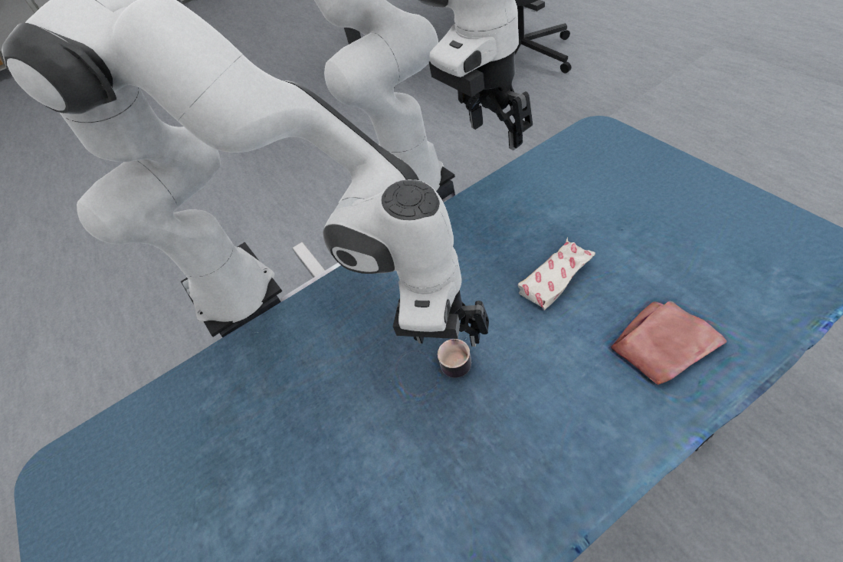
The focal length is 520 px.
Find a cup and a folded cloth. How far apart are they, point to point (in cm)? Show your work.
Cup: at (460, 360), depth: about 94.0 cm
Folded cloth: at (682, 340), depth: about 87.9 cm
Offset in the image plane: about 37.7 cm
Depth offset = 94.0 - 87.9 = 6.1 cm
Distance = sqrt(offset in the image plane^2 + depth offset^2) = sqrt(37.7^2 + 6.1^2) = 38.2 cm
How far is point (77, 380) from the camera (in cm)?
202.8
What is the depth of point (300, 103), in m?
0.65
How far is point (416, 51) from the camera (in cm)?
102.5
